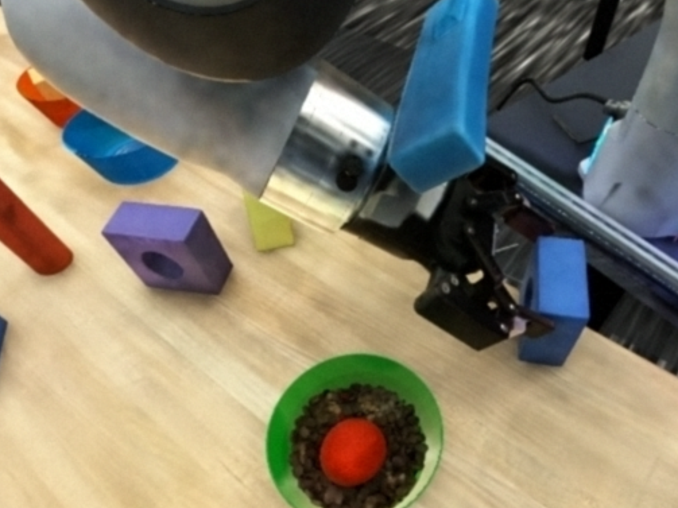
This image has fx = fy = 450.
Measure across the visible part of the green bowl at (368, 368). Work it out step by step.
Real span ≈ 12.1 cm
Edges: (265, 440), (443, 440)
Apparent span = 443 - 265 = 178 px
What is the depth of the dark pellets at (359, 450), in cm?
32.1
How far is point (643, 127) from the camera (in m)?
0.499
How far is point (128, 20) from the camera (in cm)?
13.0
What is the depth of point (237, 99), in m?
0.218
